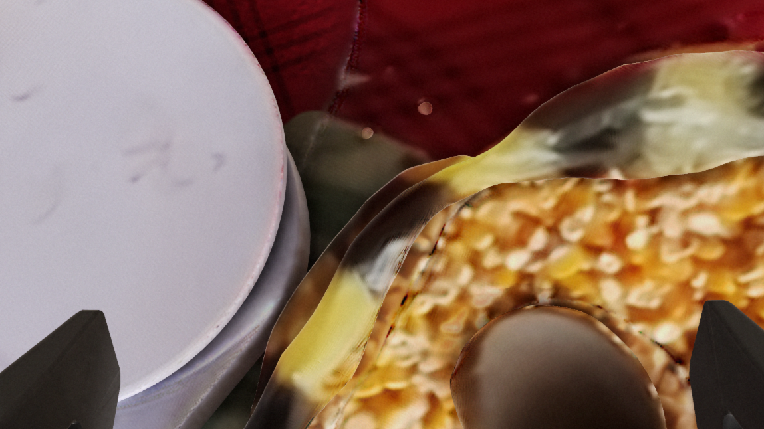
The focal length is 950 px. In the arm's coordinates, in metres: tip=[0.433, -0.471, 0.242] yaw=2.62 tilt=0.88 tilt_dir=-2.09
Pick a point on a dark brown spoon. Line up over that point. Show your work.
Dark brown spoon: pixel (564, 403)
Where the gripper would land: (413, 377)
Gap right in the image ~ 0.043 m
Gap up in the image ~ -0.008 m
Image right, in the arm's axes = (cos(yaw), sin(yaw)) = (cos(2.62), sin(2.62)) = (-0.867, 0.498)
Image up, in the arm's axes = (-sin(yaw), cos(yaw)) = (-0.498, -0.867)
Move = gap right * image right + gap up * image up = 0.043 * (-0.867, 0.498) + (-0.008) * (-0.498, -0.867) = (-0.033, 0.028) m
Target = tip + move = (0.433, -0.471) + (-0.033, 0.028) = (0.400, -0.443) m
Length of the move = sqrt((-0.033)**2 + 0.028**2) = 0.043 m
Lined up already (within 0.02 m)? 0.043 >= 0.02, so no
